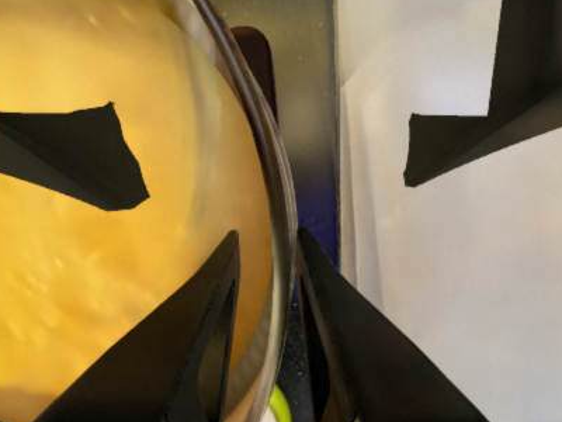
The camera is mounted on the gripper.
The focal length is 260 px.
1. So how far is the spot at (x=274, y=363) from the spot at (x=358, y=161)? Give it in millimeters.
258 millimeters.
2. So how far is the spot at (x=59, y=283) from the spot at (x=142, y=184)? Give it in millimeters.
187 millimeters.
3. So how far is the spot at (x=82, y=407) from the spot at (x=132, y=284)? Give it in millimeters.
119 millimeters.
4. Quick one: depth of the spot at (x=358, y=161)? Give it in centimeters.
30.2 centimeters.
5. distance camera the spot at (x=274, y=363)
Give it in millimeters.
88 millimeters.
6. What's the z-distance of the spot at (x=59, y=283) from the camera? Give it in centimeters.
15.2 centimeters.
